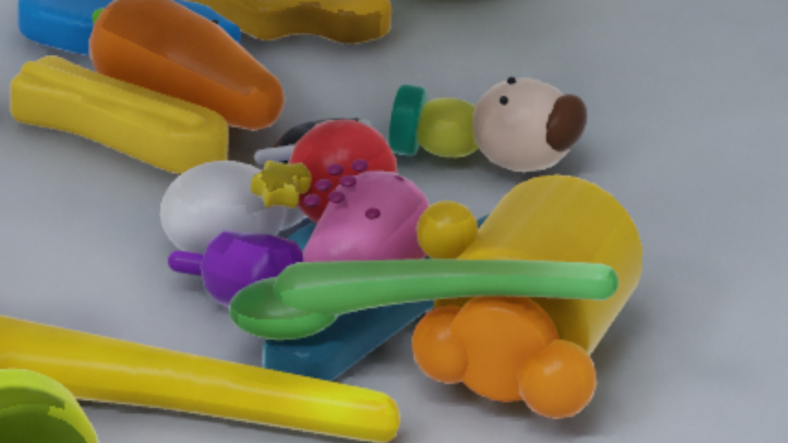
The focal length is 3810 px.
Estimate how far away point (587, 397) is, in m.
0.946
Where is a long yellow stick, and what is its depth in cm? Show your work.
Pixel: (183, 390)
Edges: (172, 409), (183, 352)
Size in pixels = √((183 - 172)² + (409 - 352)²) = 58 px
Real size ≈ 1.5 cm
Distance from the camera = focal length × real size / size in pixels = 3810 × 1.5 / 58 = 98.5 cm
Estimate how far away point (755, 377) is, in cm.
98.2
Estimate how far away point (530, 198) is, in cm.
97.8
